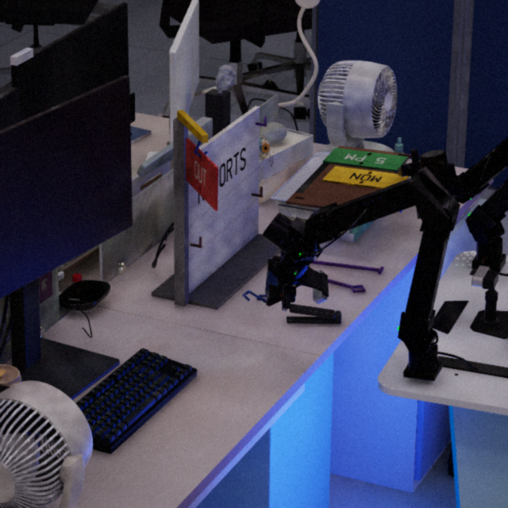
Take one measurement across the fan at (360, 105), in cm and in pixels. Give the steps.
Real size ≈ 21.3 cm
Edges: (317, 105), (395, 106)
Size in pixels = √((395 - 317)² + (106 - 105)²) = 78 px
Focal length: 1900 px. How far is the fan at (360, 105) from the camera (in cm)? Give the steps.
Depth = focal length × real size / size in pixels = 1900 × 21.3 / 78 = 518.8 cm
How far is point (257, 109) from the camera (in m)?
4.462
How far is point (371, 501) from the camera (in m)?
4.931
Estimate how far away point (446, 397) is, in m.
3.875
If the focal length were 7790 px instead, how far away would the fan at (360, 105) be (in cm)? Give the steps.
Depth = focal length × real size / size in pixels = 7790 × 21.3 / 78 = 2127.3 cm
